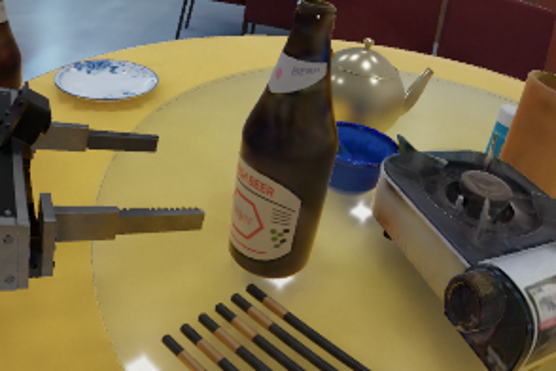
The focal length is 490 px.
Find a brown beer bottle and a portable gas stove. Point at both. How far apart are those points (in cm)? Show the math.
Brown beer bottle: pixel (269, 165), depth ≈ 34.2 cm
Portable gas stove: pixel (468, 201), depth ≈ 43.2 cm
Gap across the image ≈ 17.6 cm
Depth gap = 43.2 - 34.2 = 9.0 cm
Distance = sqrt(gap across the image^2 + depth gap^2) = sqrt(17.6^2 + 9.0^2) = 19.8 cm
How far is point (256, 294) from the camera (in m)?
0.365
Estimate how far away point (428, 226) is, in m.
0.384
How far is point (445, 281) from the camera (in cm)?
36.4
